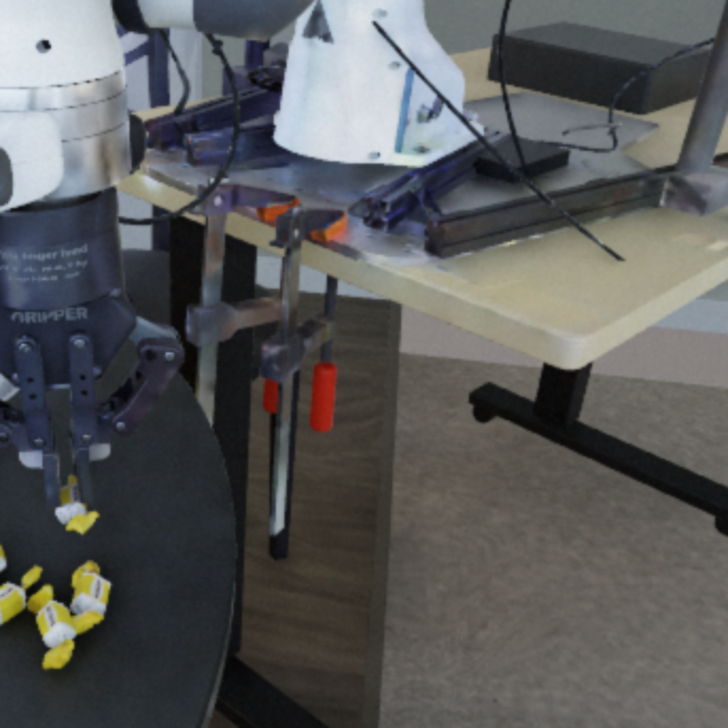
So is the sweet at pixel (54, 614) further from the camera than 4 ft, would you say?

no

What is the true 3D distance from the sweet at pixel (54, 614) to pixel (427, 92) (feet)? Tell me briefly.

2.1 ft

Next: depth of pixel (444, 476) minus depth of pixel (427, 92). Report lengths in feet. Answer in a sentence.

Pixel (444, 476) is farther by 3.6 ft.

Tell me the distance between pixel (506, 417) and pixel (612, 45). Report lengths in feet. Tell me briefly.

2.7 ft

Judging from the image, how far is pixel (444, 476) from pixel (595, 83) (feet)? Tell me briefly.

Best guess: 2.9 ft.

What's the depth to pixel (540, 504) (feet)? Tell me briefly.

6.5 ft.

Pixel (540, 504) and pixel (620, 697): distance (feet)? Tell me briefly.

Around 1.7 ft.

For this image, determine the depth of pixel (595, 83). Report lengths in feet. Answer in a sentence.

It's 4.6 ft away.

